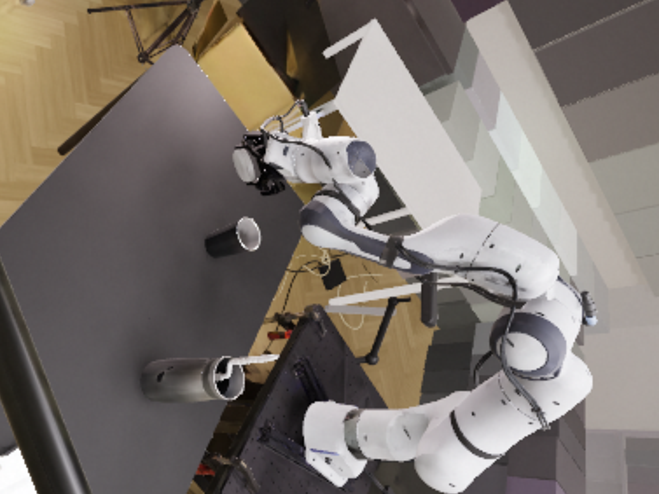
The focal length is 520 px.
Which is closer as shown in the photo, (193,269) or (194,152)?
(193,269)

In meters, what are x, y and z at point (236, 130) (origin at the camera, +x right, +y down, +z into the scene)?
(-0.265, -0.350, 1.541)

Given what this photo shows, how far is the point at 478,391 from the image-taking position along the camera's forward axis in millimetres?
1123

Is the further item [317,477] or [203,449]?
[317,477]

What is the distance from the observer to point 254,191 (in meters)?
1.542

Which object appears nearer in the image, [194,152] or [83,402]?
[83,402]

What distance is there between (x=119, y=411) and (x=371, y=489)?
0.888 metres

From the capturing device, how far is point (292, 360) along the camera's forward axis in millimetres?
1421

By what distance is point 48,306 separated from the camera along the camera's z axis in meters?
0.912

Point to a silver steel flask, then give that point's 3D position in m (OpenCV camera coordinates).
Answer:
[186,377], at (-0.269, 0.257, 0.980)

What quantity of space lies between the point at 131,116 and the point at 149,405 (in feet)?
2.291

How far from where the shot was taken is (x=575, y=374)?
101.9cm

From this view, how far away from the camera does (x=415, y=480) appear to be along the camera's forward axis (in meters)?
1.812

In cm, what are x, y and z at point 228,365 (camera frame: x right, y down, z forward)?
(-18.7, 22.9, 98.8)

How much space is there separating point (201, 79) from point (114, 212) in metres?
0.552

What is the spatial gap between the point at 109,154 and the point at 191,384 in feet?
1.853

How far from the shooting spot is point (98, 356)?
98.5 centimetres

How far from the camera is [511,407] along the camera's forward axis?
105.9 cm
